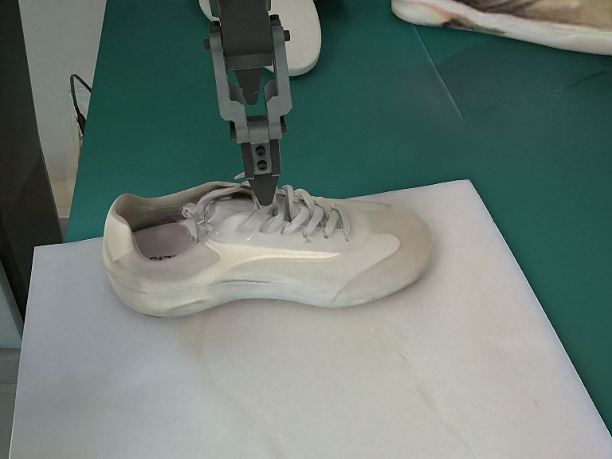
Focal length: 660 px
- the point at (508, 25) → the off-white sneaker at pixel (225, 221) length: 472 mm
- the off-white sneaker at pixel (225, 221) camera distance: 433 mm
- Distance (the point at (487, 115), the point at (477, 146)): 50 mm
